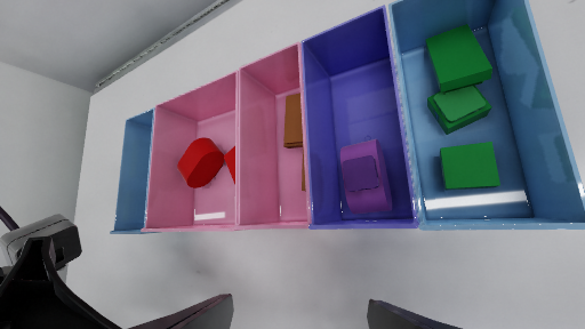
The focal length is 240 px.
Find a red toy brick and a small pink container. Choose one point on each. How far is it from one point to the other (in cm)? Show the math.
Red toy brick: at (199, 171), depth ≈ 31.2 cm
Small pink container: at (278, 179), depth ≈ 28.6 cm
Gap in the image plane ≈ 10.6 cm
Depth gap = 31.2 - 28.6 = 2.6 cm
Distance = √(gap in the image plane² + depth gap²) = √(10.6² + 2.6²) = 10.9 cm
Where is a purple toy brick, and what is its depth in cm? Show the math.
Position in the image: (358, 160)
Opposite edges: (358, 143), (371, 212)
Apparent span = √((371 - 358)² + (212 - 143)²) = 70 px
Actual span ≈ 6.0 cm
Distance from the camera = focal length · actual span / apparent span = 240 · 6.0 / 70 = 20.6 cm
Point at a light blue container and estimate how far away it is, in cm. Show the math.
Position in the image: (127, 207)
Opposite edges: (130, 117), (135, 234)
Apparent span = √((135 - 130)² + (234 - 117)²) = 117 px
Actual span ≈ 17.4 cm
Distance from the camera = focal length · actual span / apparent span = 240 · 17.4 / 117 = 35.7 cm
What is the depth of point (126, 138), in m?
0.354
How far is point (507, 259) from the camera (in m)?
0.178
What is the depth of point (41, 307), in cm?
14.7
